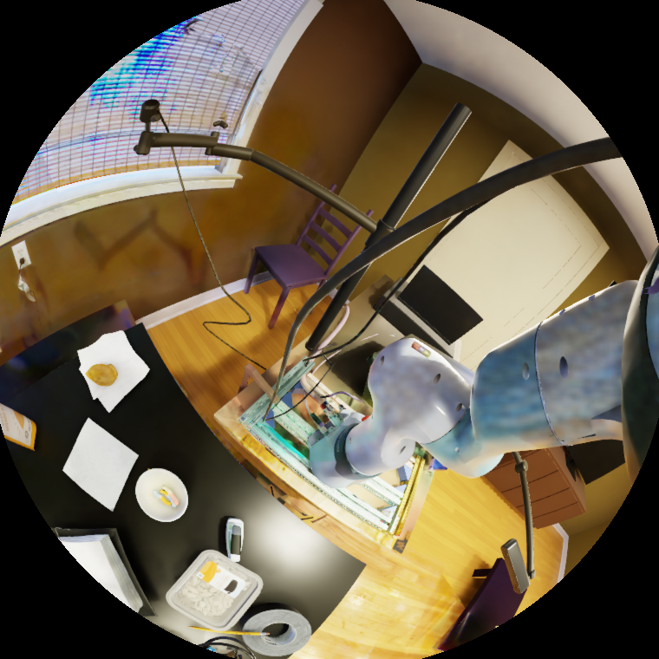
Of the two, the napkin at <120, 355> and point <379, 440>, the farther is the napkin at <120, 355>.
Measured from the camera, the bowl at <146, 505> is 28 centimeters away.
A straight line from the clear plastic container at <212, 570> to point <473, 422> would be 52 centimeters long.
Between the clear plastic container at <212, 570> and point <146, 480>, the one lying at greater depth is point <146, 480>.
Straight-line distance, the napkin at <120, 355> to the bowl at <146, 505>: 40 centimeters.
